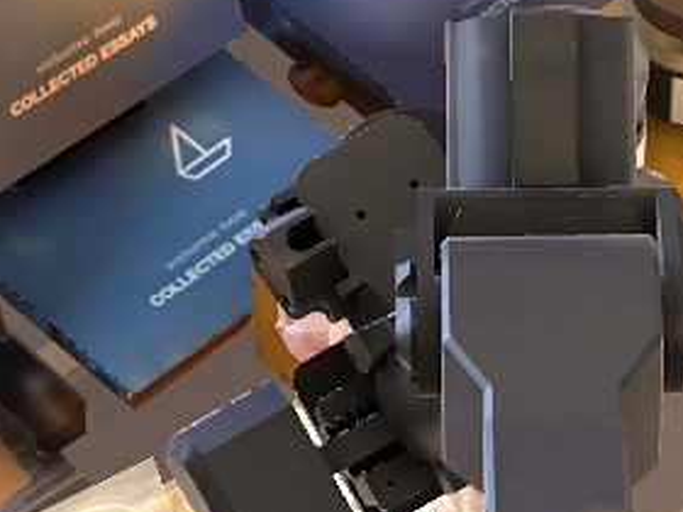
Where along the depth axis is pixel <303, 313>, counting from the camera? 1.49 metres
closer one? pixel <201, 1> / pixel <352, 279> Pixel <352, 279>
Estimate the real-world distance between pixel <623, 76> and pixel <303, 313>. 0.14 metres
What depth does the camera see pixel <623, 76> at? 1.43 metres
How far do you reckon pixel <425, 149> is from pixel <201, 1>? 0.36 metres
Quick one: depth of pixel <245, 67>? 1.89 metres
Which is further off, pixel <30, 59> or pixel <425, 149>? Pixel <30, 59>
